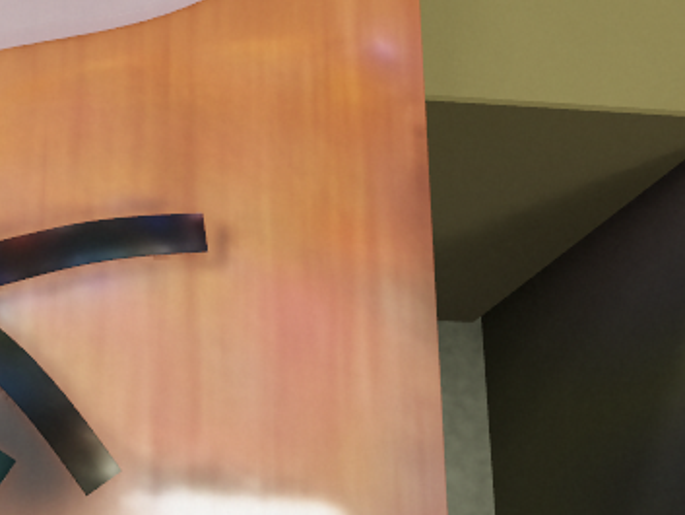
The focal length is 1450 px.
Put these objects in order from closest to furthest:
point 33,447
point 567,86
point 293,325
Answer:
point 33,447
point 293,325
point 567,86

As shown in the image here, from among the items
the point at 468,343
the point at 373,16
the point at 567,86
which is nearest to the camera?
the point at 373,16

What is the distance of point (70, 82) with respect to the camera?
711mm

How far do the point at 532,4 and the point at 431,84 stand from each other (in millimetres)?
101

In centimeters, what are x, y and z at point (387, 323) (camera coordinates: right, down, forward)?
(2.2, 3.2, 71.5)

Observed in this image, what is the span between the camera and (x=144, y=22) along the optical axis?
731 millimetres

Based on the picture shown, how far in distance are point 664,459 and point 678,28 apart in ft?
1.09

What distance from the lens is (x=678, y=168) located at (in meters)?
1.13

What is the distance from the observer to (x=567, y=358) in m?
1.33

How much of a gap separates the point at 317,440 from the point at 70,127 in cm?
19.3

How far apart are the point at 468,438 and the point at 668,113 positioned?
57.7 centimetres

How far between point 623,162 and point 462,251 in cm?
23.8

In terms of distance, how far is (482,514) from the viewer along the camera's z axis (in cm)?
149.1

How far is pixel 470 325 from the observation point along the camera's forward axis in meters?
1.55

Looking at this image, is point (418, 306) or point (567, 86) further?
point (567, 86)

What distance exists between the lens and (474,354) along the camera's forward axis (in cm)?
153.9

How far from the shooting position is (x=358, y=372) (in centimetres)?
70.4

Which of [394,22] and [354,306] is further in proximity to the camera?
[394,22]

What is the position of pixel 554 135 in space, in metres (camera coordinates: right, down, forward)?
(0.150, -0.087, 1.045)

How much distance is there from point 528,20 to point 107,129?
0.40 m

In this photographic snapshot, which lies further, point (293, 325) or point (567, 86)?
point (567, 86)

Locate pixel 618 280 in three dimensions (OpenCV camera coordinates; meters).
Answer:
(0.229, 0.019, 1.230)

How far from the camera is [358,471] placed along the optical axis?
690 mm
